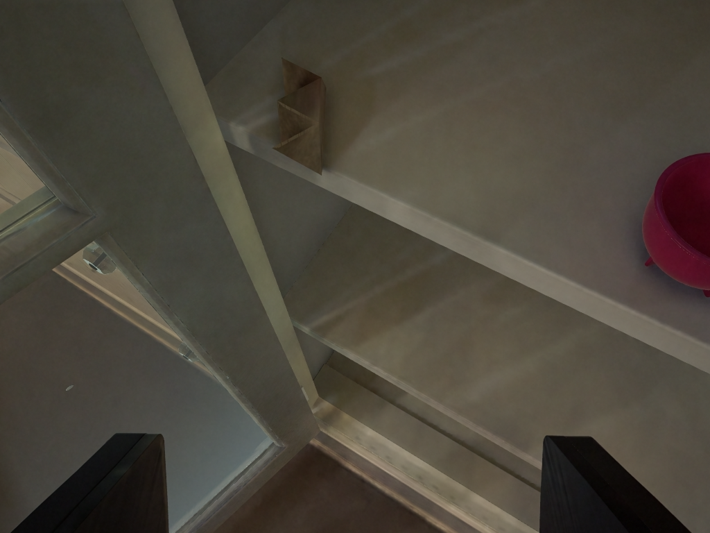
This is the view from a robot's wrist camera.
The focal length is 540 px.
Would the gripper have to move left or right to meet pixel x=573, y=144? Right.
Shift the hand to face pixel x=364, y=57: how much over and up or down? Right: 0.006 m; up: 0.129 m.
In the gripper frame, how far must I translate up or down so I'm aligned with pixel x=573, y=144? Up: 0.074 m.
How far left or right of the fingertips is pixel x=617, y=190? Right: 0.129 m.
